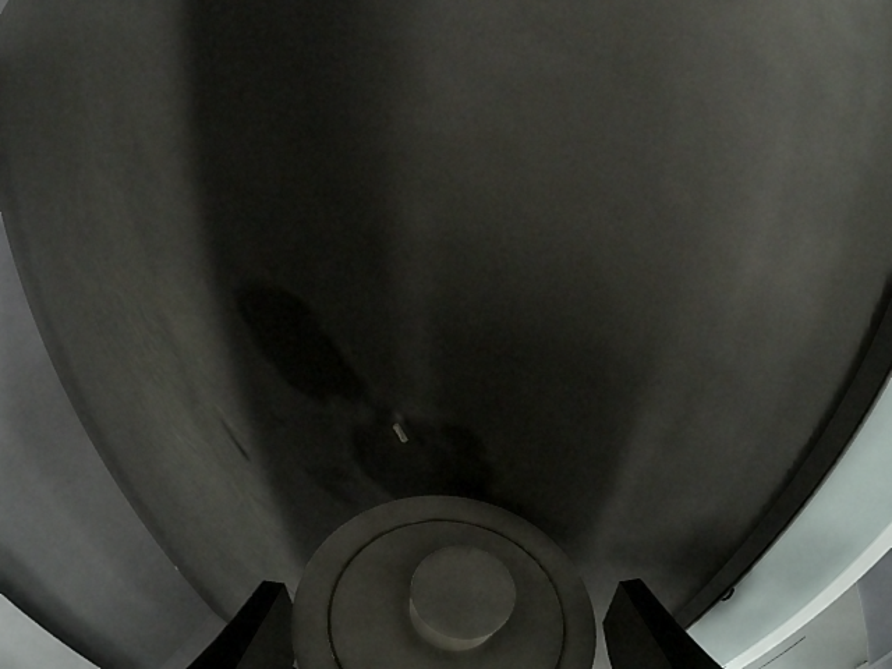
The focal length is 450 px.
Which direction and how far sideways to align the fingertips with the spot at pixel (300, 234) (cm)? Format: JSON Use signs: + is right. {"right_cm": -4}
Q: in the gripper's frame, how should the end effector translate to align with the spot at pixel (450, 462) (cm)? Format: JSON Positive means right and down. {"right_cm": 0, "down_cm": -2}
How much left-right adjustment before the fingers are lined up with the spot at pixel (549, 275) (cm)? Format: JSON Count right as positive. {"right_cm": 2}
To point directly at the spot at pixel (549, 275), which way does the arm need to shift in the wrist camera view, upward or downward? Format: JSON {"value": "up"}
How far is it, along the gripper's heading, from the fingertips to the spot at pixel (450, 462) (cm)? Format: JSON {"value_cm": 4}
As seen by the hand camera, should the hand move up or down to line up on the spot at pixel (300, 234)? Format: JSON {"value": "up"}
